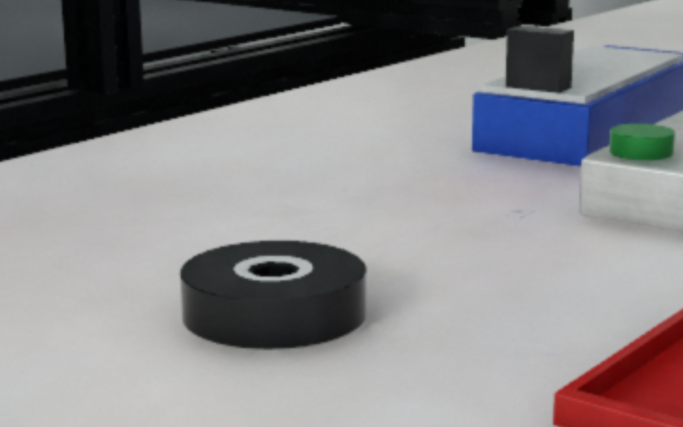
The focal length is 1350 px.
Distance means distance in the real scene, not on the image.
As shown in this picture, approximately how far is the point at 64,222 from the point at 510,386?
0.199m

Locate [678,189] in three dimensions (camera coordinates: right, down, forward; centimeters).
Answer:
(11.2, -0.8, 44.7)

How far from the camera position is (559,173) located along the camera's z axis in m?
0.530

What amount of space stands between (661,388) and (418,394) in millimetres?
58

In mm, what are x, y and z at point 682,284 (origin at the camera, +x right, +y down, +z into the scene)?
(102, 21, 404)

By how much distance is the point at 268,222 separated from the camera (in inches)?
18.45

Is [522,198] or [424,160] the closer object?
[522,198]

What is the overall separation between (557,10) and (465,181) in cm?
46.7

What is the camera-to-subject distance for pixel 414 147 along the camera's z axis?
1.881 feet

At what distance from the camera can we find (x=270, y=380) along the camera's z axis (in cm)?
33.7

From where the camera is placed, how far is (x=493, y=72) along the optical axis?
2.424ft

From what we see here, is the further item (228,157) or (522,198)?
(228,157)

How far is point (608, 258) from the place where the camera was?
0.429 m

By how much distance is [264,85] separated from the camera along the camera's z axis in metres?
0.860

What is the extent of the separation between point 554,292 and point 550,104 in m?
0.156

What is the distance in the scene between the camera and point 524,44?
540mm
